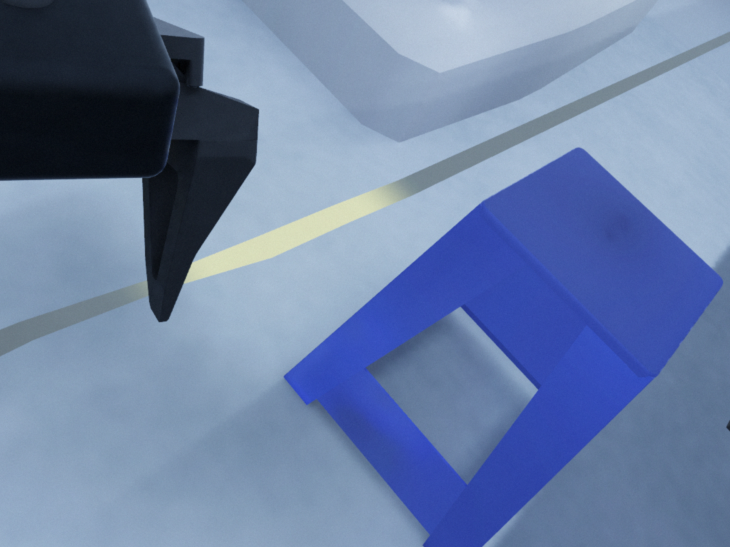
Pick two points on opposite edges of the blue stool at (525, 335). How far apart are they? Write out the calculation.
True span: about 51.7 cm
Opposite edges: (375, 468), (658, 219)
Span in the image = sqrt((658 - 375)^2 + (468 - 219)^2) = 377 px
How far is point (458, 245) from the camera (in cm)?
74.1
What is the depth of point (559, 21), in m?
1.652
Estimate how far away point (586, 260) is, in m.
0.722
